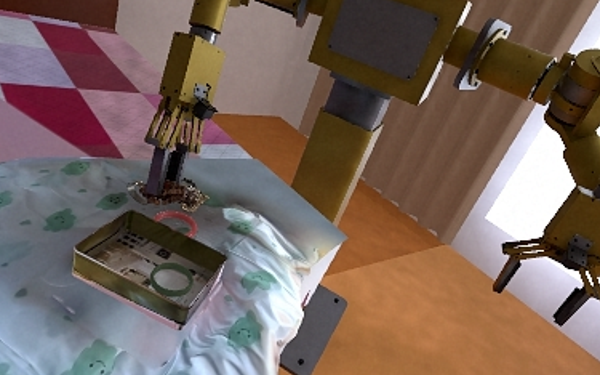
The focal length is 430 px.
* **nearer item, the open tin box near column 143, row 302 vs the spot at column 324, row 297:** The open tin box near column 143, row 302.
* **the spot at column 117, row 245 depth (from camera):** 0.721 meters.
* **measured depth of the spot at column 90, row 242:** 0.665 meters.
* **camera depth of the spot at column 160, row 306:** 0.616 meters.
